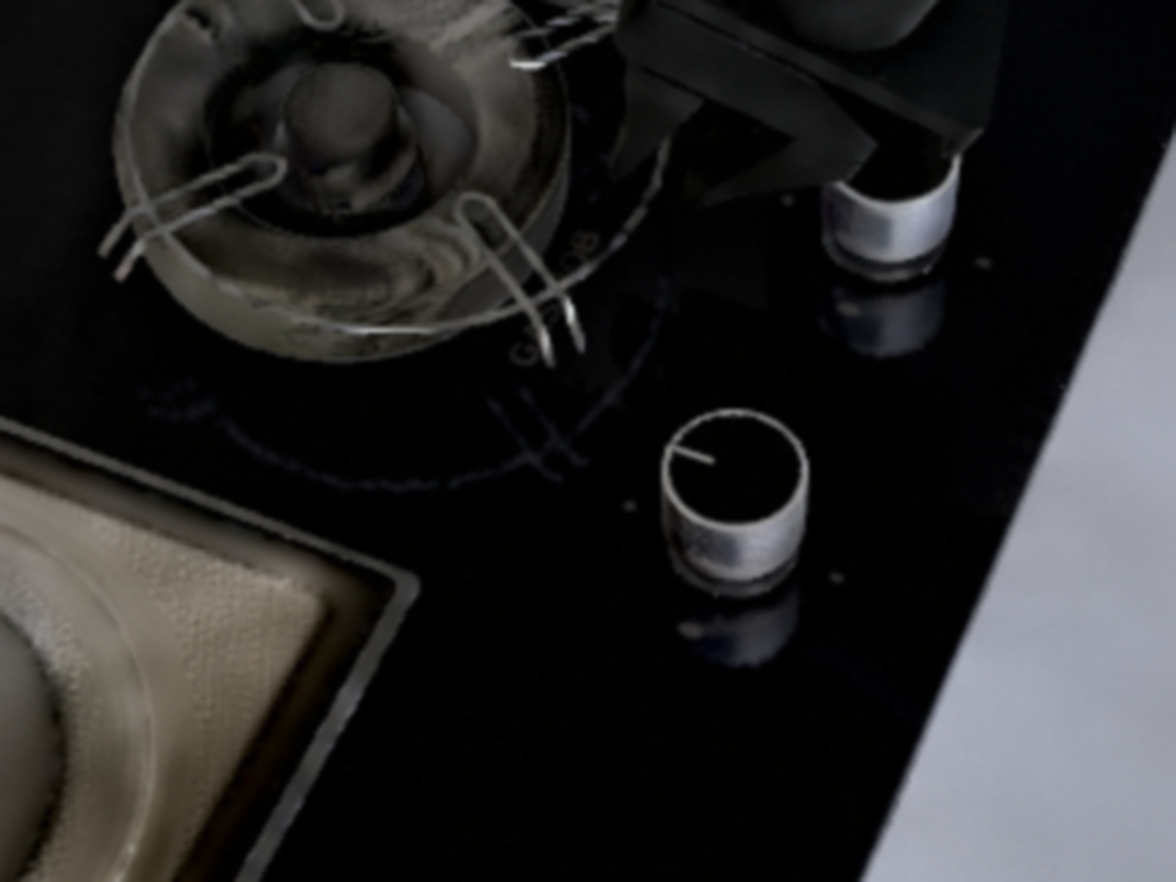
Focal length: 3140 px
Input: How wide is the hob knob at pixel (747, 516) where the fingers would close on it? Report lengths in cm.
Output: 3.6
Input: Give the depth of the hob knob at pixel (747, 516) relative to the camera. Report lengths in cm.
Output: 78.3
